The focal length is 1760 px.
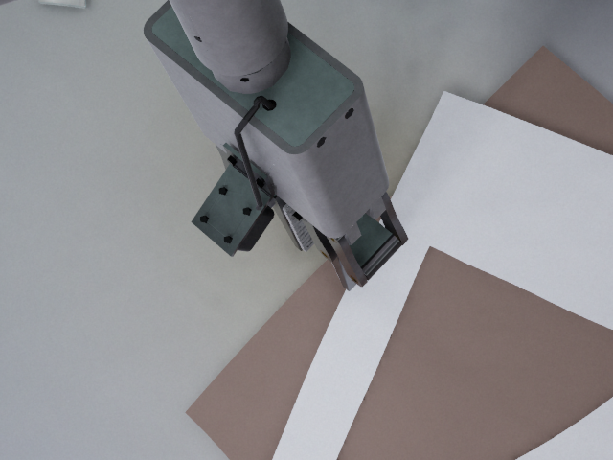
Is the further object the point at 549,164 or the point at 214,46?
the point at 549,164

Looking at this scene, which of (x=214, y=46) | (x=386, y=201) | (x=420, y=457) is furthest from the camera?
(x=420, y=457)

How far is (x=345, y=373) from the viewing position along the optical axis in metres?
0.918

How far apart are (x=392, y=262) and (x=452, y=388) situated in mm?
74

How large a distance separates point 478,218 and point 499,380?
0.289ft

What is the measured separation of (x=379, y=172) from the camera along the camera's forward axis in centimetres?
78.1

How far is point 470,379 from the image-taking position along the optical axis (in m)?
0.917

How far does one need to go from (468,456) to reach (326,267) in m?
0.125

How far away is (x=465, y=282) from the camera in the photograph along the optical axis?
93.1 centimetres

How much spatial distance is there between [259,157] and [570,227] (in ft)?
0.769

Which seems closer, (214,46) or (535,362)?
(214,46)

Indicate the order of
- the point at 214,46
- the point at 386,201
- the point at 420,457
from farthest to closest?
the point at 420,457, the point at 386,201, the point at 214,46

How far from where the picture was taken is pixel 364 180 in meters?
0.774

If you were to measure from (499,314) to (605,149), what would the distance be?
0.109 metres

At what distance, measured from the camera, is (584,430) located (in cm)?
90.6

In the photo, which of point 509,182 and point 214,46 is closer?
point 214,46

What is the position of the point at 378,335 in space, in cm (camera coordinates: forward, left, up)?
(92.3, -3.8, -5.6)

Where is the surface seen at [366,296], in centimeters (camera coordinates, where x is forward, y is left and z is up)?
(92.9, -3.2, -3.5)

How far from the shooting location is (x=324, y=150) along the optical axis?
724mm

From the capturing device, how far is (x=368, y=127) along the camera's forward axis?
0.743 metres

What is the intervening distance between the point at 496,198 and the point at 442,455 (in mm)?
141

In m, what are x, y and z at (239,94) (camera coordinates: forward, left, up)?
(0.728, 0.028, 0.056)

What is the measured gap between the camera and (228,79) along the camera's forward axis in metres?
0.718
